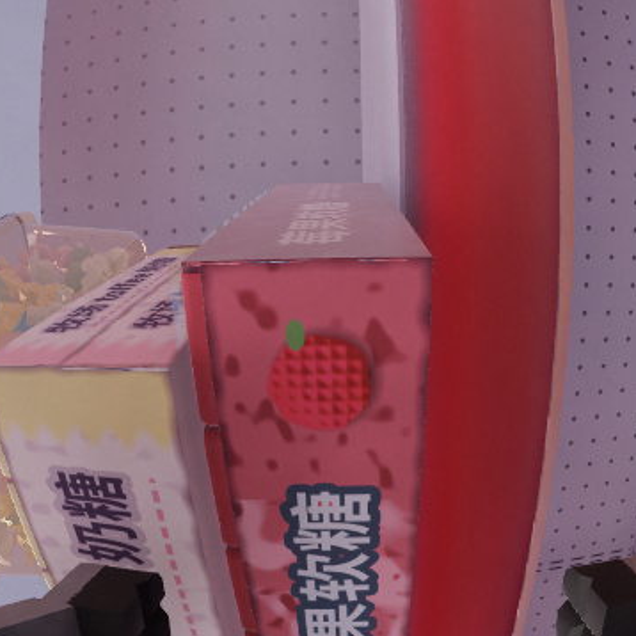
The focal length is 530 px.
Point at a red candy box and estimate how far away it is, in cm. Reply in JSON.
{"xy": [343, 429], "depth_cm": 8.7}
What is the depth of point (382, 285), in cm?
7.9
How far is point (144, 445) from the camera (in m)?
0.082
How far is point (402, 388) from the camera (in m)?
0.085
